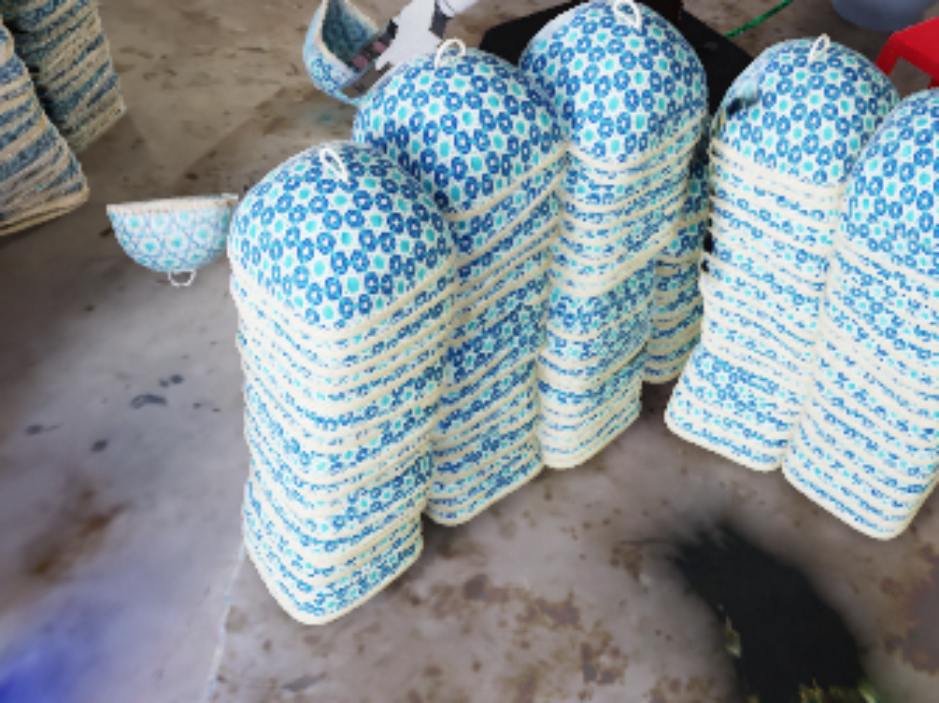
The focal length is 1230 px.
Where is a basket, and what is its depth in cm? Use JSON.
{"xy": [483, 102], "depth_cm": 145.0}
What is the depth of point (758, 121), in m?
1.634
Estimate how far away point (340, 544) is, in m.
1.633
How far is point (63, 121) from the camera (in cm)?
241.3
